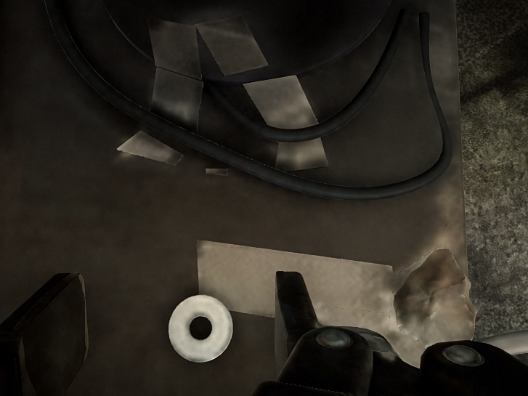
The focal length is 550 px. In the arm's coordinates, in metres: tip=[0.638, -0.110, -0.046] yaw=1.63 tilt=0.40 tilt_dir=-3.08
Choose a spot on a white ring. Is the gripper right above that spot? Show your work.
White ring: at (216, 313)
Where the gripper would land: (194, 309)
Offset right in the picture ≈ 0.007 m
Offset up in the picture ≈ -0.001 m
Picture right, in the arm's axes = (cos(yaw), sin(yaw)) = (cos(1.63), sin(1.63)) = (-0.059, 0.998)
Picture up, in the arm's axes = (-sin(yaw), cos(yaw)) = (-0.998, -0.059)
Move = offset right · picture right + offset up · picture up = 0.007 · (-0.059, 0.998) + (-0.001) · (-0.998, -0.059) = (0.001, 0.007) m
Goal = tip + move = (0.638, -0.110) + (0.001, 0.007) = (0.639, -0.103) m
Length of the move = √(0.001² + 0.007²) = 0.007 m
Lined up (within 0.02 m)? 0.007 < 0.02, so yes
